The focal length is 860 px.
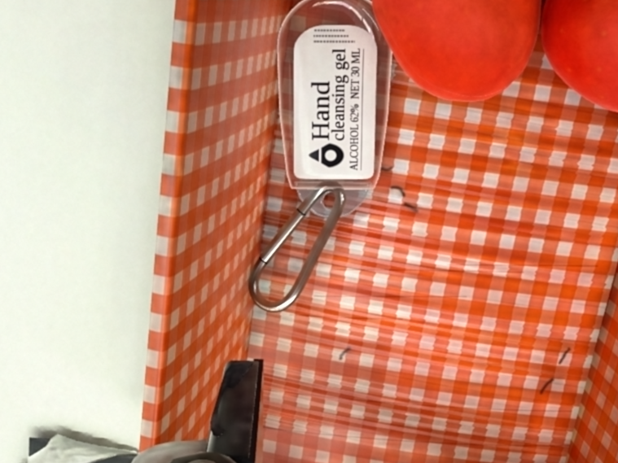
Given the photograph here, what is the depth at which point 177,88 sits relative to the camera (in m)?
0.207

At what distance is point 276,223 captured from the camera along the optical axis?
1.025 ft

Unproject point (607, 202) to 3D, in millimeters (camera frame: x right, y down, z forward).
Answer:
(105, -10, 307)

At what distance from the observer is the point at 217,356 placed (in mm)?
276

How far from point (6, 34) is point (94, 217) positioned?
2.79 inches

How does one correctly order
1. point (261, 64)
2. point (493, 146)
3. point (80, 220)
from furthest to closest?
1. point (80, 220)
2. point (493, 146)
3. point (261, 64)

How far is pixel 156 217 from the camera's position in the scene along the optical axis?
1.047 feet

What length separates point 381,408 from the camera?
12.76 inches

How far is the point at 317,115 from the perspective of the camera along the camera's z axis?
0.279 meters

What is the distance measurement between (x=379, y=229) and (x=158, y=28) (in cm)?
10.4

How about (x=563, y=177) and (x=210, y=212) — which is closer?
(x=210, y=212)

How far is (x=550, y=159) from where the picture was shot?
0.988 ft

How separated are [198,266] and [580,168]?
0.144 m

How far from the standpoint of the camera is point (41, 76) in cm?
30.6

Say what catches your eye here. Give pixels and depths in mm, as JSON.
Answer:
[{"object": "red plush fruit", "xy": [607, 43], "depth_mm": 237}, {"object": "hand sanitizer bottle", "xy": [337, 39], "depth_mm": 272}]

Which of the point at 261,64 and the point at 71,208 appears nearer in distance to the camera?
the point at 261,64

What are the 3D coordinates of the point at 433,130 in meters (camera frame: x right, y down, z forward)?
(0.043, -0.034, 0.298)

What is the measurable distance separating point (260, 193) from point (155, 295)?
85 mm
